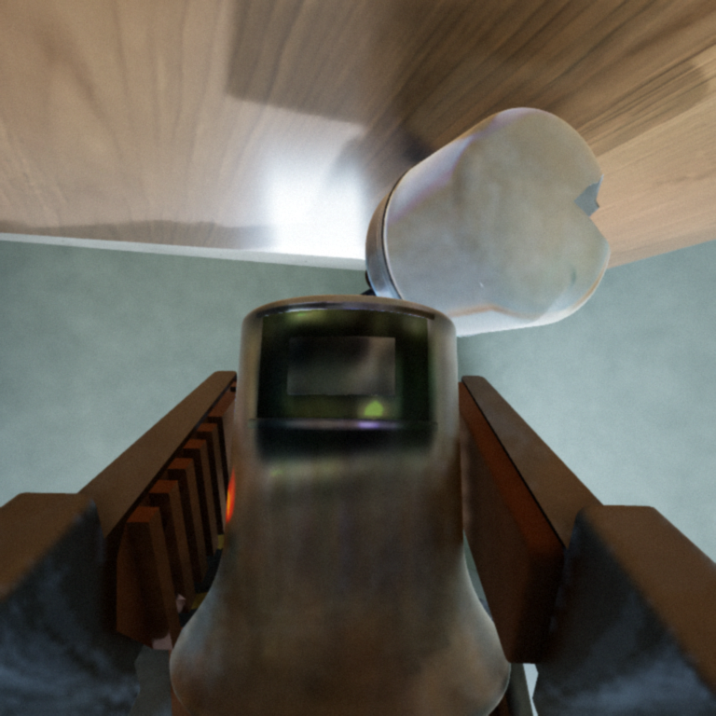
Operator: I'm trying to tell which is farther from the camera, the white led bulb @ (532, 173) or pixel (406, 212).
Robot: Pixel (406, 212).
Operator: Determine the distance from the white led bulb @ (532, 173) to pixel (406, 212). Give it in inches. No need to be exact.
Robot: 2 inches.
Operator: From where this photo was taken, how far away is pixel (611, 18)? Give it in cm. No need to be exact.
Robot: 14 centimeters.
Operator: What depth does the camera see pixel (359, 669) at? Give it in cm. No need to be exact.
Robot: 4 centimeters.
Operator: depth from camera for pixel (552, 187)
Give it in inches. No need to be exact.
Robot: 6 inches.
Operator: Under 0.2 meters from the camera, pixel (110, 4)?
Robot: Yes.
